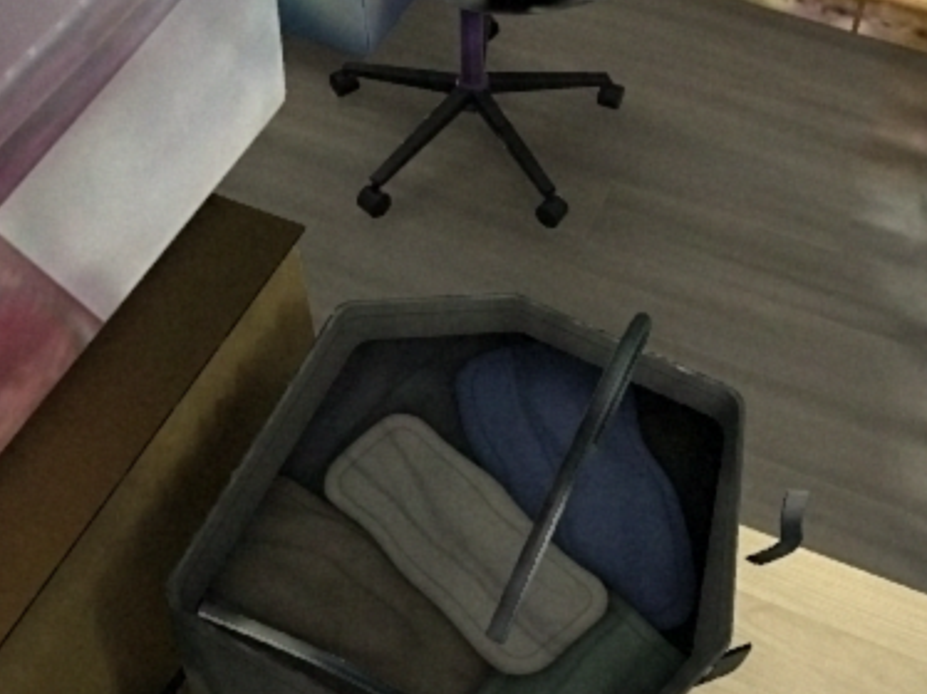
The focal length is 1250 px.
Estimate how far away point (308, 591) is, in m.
0.901
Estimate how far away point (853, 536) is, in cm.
220.4
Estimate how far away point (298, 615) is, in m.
0.888
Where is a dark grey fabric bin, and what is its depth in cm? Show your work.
Location: (591, 546)
Edges: (200, 524), (738, 524)
Size in the image = 738 − 200 = 538 px
Real size ≈ 39.4 cm
Depth = focal length × real size ÷ size in the image = 1250 × 39.4 ÷ 538 = 91.5 cm
